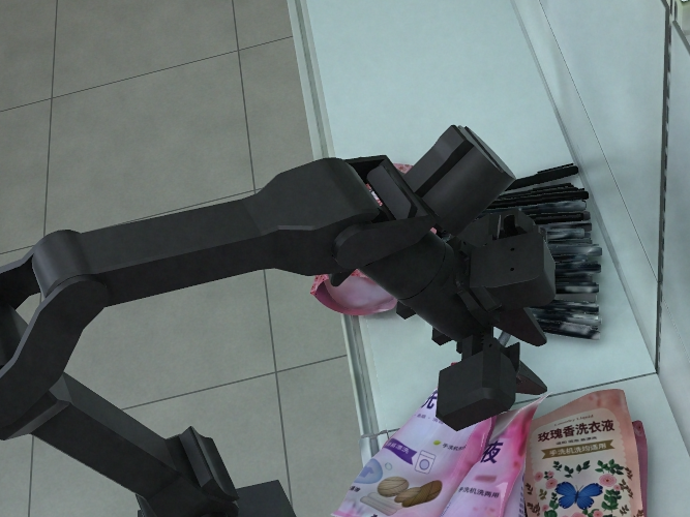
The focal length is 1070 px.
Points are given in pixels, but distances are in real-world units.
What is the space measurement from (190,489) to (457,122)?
620 mm

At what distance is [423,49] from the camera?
1386 millimetres

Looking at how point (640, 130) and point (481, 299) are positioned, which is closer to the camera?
point (481, 299)

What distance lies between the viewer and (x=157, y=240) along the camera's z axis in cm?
68.2

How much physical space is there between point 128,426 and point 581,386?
453mm

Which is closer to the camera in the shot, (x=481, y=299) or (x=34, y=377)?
(x=34, y=377)

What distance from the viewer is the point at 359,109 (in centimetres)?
133.6

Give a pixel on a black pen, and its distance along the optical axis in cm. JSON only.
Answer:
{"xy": [555, 174], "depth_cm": 119.2}

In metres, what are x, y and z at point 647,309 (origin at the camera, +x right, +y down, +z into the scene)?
(0.285, 0.048, 1.000)

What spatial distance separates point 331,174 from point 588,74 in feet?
1.26

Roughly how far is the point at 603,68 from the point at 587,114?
13.6cm

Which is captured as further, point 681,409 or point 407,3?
point 407,3

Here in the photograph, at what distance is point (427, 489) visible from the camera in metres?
0.94

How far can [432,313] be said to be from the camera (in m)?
0.80

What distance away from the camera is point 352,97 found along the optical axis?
135.1 centimetres

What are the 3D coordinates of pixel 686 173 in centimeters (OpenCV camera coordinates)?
(23.9, -6.0, 73.9)

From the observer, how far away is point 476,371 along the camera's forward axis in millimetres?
778

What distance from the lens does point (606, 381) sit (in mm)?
1030
